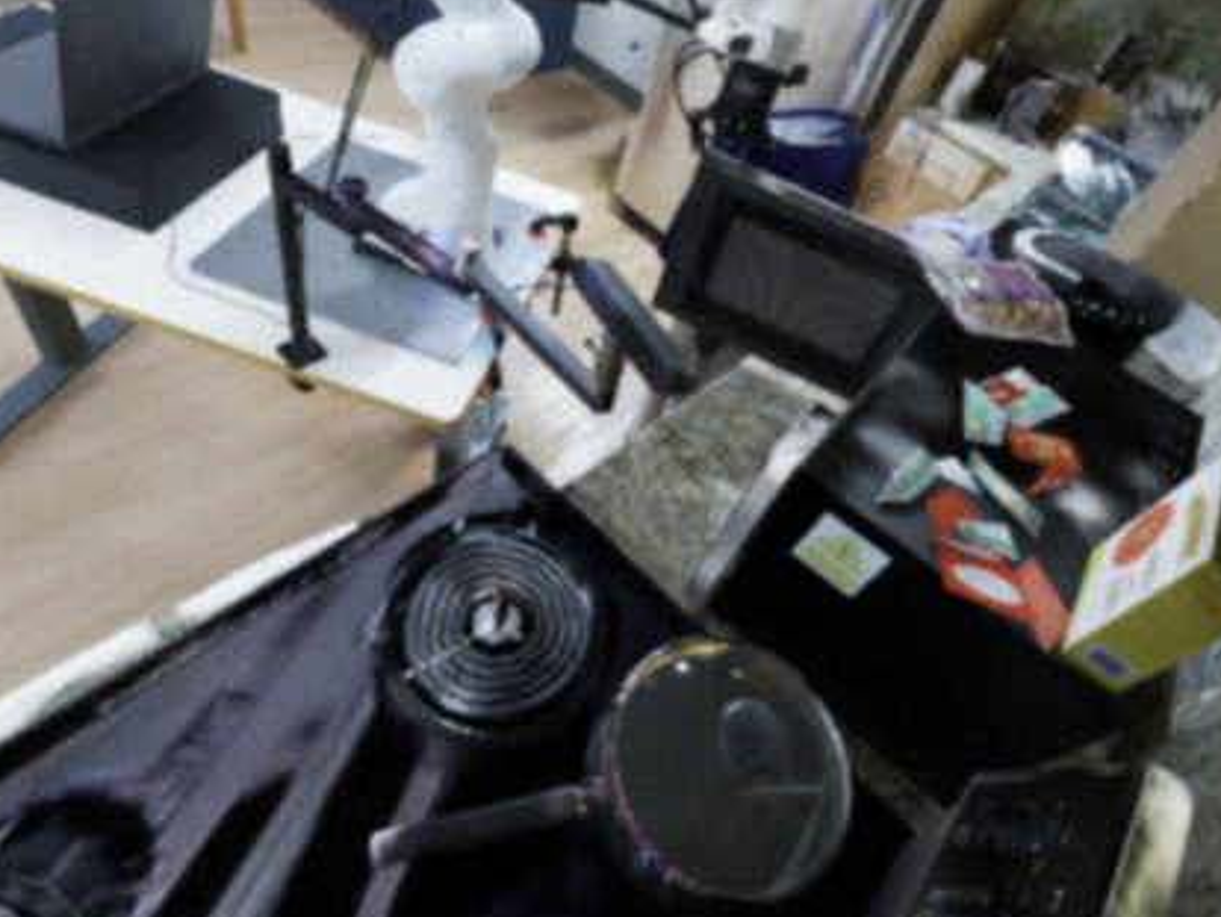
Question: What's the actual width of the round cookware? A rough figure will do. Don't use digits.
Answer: twenty centimetres

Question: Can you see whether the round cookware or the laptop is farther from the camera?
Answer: the laptop

